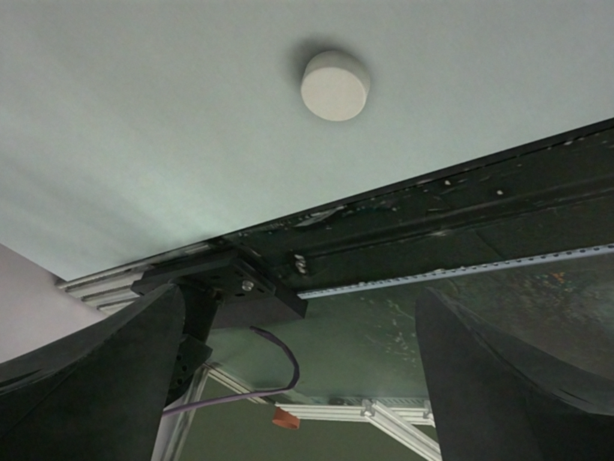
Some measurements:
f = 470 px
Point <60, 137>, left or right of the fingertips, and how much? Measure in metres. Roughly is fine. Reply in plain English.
Roughly 0.22 metres left for point <60, 137>.
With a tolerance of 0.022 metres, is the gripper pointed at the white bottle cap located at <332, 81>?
nope
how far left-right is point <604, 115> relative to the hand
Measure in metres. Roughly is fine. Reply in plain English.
Maybe 0.18 metres right.
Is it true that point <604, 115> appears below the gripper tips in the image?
Nope.
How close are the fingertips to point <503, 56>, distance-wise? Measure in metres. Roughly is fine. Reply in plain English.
About 0.20 metres.
